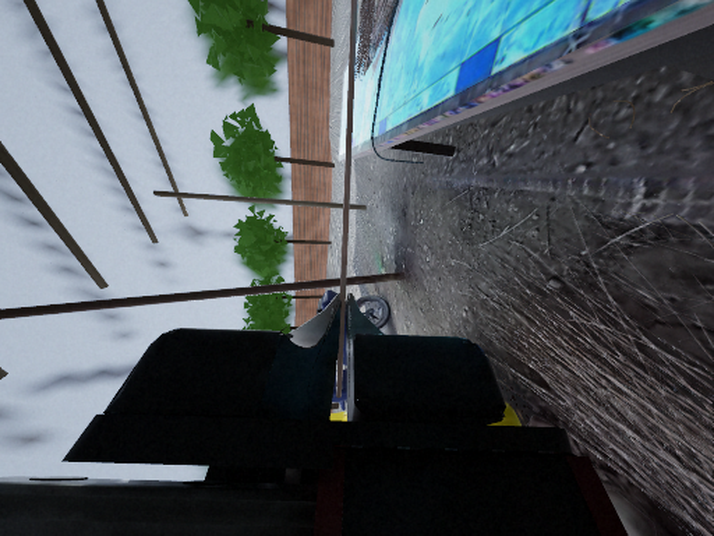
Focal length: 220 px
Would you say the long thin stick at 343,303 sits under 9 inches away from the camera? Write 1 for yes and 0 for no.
1
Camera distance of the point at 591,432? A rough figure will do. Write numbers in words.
twenty-one inches
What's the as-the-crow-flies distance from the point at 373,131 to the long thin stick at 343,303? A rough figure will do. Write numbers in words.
nineteen inches
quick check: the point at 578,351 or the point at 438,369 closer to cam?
the point at 438,369
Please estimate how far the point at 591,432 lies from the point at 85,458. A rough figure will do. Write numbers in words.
thirty-four inches
